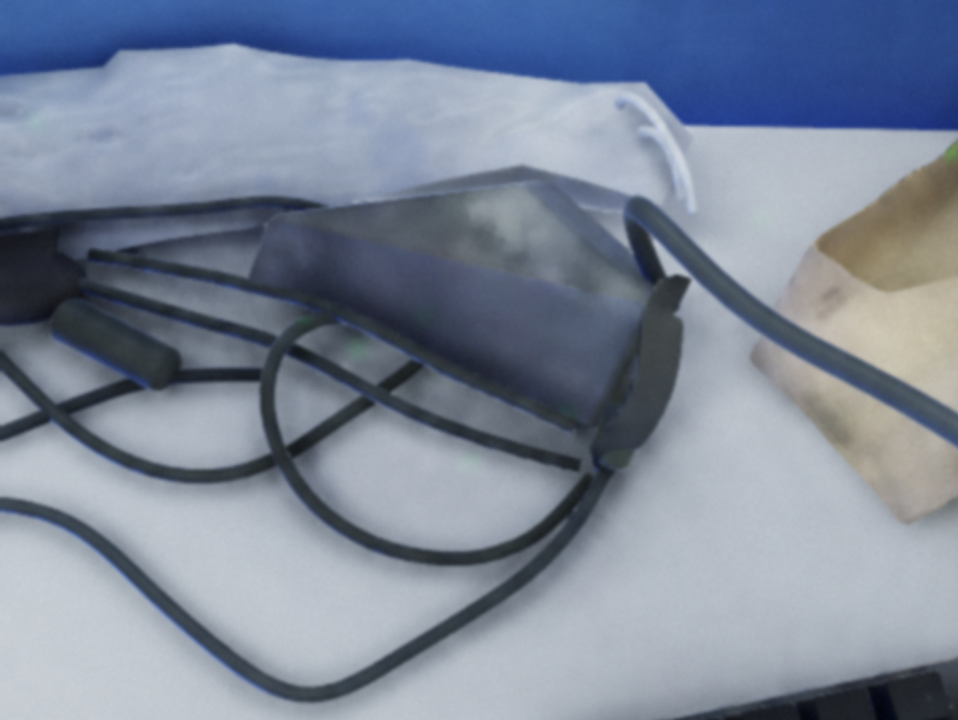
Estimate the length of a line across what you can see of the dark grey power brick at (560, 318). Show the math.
Actual size ≈ 11.6 cm
Opposite edges: (349, 204), (675, 380)
Apparent size = √((675 − 349)² + (380 − 204)²) = 370 px
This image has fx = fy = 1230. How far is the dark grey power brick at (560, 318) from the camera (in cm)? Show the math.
Distance from the camera = focal length × actual size / apparent size = 1230 × 11.6 / 370 = 38.6 cm
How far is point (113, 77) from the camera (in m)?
0.410
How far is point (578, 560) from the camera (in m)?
0.369
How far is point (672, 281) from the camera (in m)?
0.348
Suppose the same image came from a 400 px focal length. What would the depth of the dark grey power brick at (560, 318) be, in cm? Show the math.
Distance from the camera = focal length × actual size / apparent size = 400 × 11.6 / 370 = 12.5 cm
